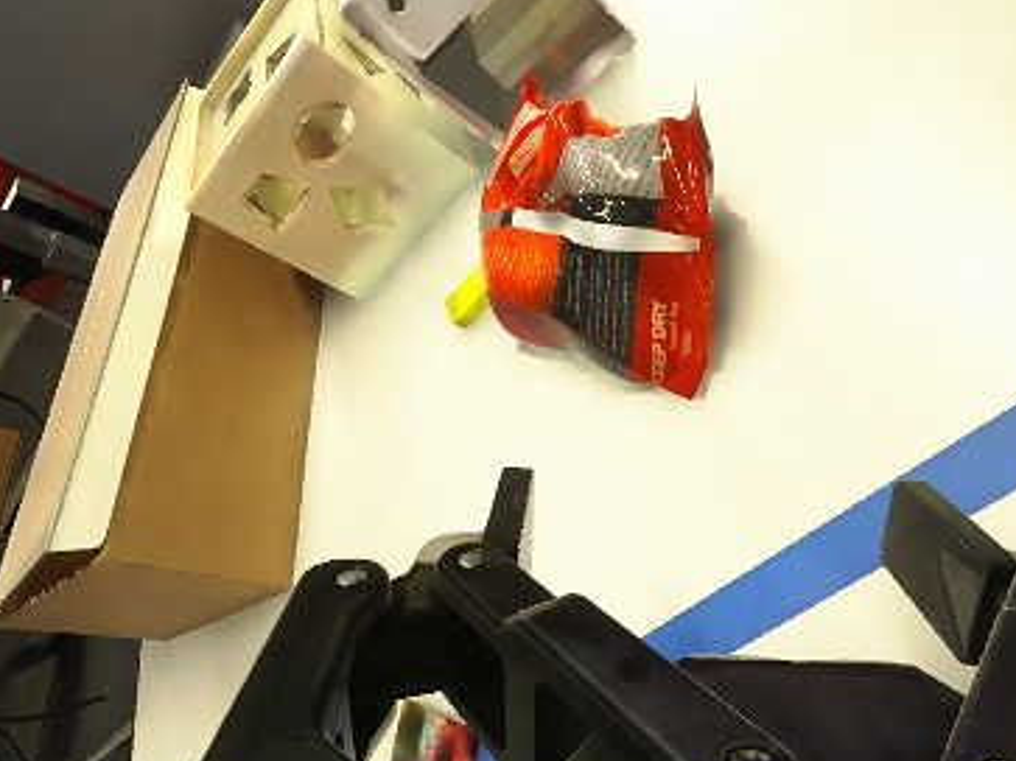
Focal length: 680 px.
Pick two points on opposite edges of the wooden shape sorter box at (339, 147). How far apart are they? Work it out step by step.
Real size ≈ 20.5 cm
Endpoints: (218, 67), (441, 214)
Size in the image = √((441 - 218)² + (214 - 67)²) = 267 px
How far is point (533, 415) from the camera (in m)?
0.372
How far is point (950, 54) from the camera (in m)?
0.279
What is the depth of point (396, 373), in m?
0.478
